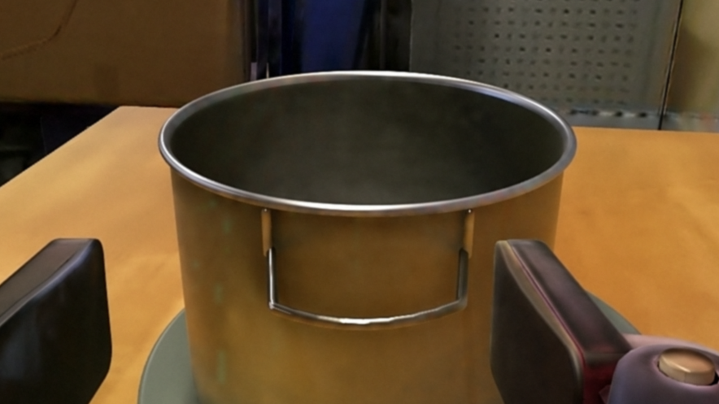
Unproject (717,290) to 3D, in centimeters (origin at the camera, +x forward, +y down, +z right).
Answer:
(31.9, 3.9, 15.7)

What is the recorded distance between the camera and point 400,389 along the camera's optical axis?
144 millimetres

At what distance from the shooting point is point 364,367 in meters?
0.141

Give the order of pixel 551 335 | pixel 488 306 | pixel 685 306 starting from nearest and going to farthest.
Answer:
pixel 551 335 → pixel 488 306 → pixel 685 306

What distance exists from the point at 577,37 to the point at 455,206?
1529 mm

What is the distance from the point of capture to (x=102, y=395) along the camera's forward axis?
253 millimetres

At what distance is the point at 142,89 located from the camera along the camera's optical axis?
144.5 cm

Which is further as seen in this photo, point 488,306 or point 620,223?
point 620,223

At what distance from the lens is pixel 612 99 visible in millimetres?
1590

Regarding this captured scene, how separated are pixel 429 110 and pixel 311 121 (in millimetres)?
35

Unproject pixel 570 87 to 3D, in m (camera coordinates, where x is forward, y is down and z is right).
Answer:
(1.590, -0.255, 0.468)

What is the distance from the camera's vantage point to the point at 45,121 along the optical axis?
1531mm

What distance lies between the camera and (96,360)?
104 millimetres

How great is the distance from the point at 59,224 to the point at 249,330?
264 mm

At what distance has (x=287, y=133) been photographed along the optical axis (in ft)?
0.690

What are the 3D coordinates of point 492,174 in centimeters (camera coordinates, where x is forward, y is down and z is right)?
(20.2, -0.8, 3.7)

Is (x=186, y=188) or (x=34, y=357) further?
(x=186, y=188)

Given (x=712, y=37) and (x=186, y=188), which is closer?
(x=186, y=188)

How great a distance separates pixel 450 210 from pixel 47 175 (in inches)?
14.46

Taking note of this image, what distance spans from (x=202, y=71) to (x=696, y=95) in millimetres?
973

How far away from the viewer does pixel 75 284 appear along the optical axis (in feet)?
0.306

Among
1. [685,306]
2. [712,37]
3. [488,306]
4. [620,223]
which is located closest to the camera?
[488,306]

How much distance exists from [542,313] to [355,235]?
2.00 inches
